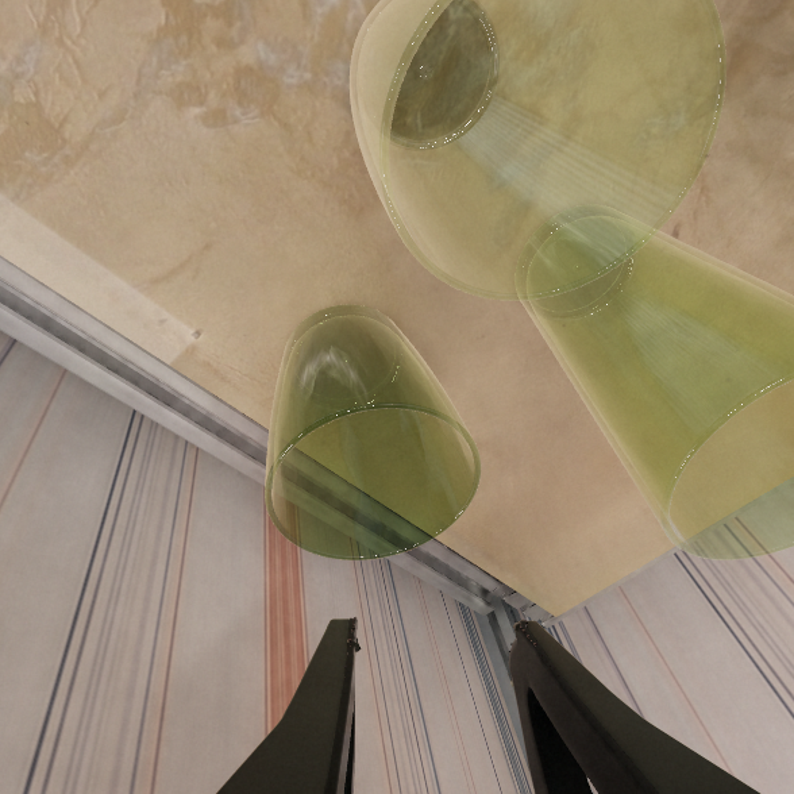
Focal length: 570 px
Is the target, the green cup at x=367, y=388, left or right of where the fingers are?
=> left
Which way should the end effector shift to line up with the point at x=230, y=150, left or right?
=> left
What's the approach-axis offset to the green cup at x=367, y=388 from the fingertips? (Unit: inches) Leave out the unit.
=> 3.7
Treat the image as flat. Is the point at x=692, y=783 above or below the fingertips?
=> below
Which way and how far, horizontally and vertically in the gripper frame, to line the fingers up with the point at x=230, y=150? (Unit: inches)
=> left 2.6 / up 3.8
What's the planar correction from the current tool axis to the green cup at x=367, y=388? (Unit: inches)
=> left 0.5 / up 0.7
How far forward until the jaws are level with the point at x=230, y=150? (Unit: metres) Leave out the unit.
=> 0.149
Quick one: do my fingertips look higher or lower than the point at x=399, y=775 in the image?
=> higher
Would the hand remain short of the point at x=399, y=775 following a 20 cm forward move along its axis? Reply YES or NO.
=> NO
